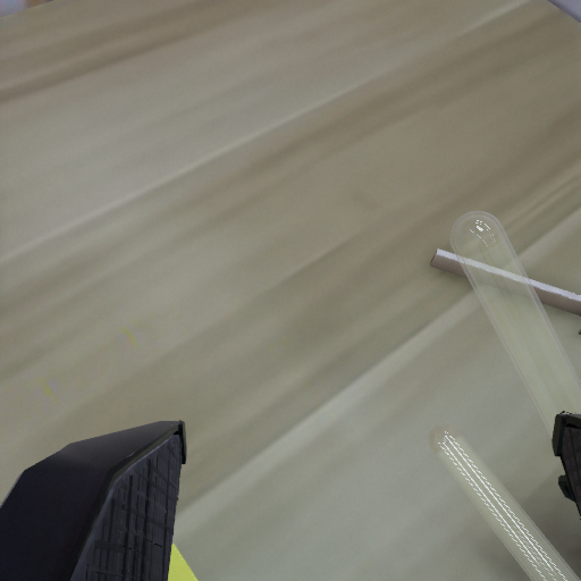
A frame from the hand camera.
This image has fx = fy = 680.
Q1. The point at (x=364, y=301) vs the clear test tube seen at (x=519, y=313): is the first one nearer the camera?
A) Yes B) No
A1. B

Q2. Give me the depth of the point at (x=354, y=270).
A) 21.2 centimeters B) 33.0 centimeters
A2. B

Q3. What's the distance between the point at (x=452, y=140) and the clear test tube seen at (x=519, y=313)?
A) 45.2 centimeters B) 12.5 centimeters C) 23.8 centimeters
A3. C

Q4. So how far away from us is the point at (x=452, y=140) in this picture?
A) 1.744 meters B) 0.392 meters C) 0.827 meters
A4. B

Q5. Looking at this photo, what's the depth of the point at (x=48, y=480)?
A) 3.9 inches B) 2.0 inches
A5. B

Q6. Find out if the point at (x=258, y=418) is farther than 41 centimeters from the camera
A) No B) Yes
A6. A

